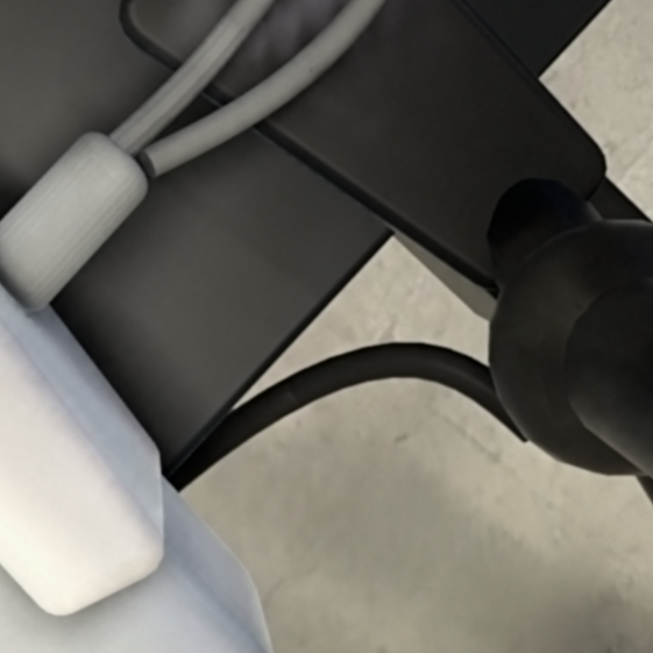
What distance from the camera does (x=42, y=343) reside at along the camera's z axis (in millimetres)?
133

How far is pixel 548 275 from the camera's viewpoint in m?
0.139

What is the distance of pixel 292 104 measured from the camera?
0.152m

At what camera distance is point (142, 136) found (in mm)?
141

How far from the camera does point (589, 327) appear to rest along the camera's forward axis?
0.130 meters

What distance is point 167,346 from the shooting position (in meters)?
0.164

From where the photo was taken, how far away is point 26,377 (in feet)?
0.394

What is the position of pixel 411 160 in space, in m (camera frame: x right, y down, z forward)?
(0.010, -0.019, 0.154)

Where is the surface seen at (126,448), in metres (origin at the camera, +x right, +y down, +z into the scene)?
(-0.021, 0.013, 0.139)

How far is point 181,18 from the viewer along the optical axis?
0.490 ft

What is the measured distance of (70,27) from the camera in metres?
0.158
